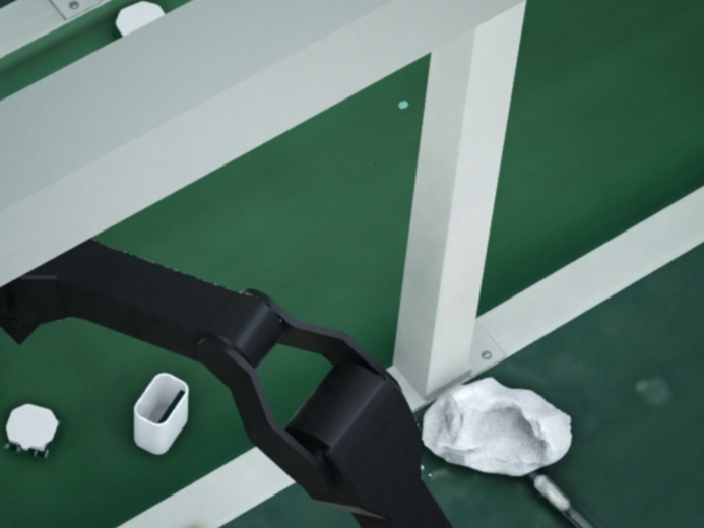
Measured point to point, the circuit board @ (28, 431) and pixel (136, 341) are 0.4 ft apart.
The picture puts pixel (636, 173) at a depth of 8.7 ft.
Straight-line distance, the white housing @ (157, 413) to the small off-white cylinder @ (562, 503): 1.0 ft.
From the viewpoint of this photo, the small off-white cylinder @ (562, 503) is 8.1 ft away.
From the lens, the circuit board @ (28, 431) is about 8.2 ft away.
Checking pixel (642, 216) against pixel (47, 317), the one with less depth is pixel (47, 317).
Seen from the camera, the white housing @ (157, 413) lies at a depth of 8.3 ft.
